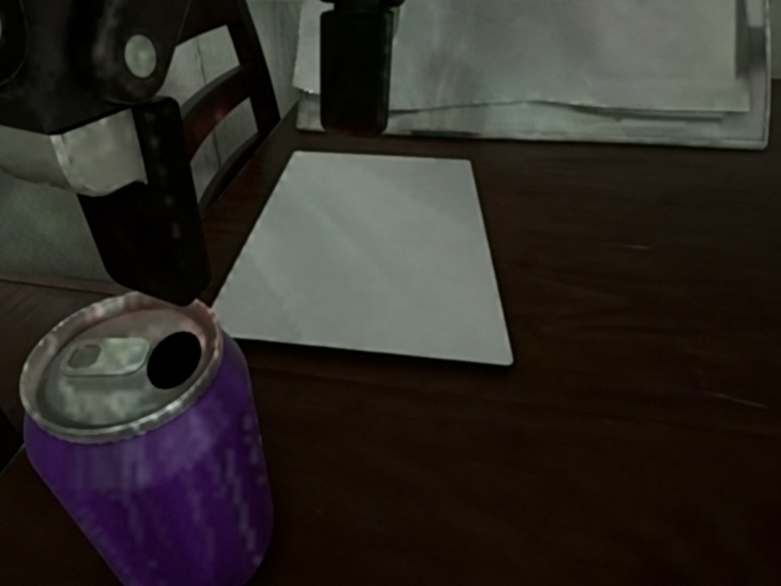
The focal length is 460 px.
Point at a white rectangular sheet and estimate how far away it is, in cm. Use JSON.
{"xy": [379, 287], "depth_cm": 33.5}
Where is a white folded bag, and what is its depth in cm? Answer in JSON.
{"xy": [627, 24], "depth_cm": 56.1}
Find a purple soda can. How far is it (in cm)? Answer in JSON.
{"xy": [160, 376], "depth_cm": 12.9}
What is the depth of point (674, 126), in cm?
55.3
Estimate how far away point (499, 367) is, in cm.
27.8
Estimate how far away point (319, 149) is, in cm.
55.8
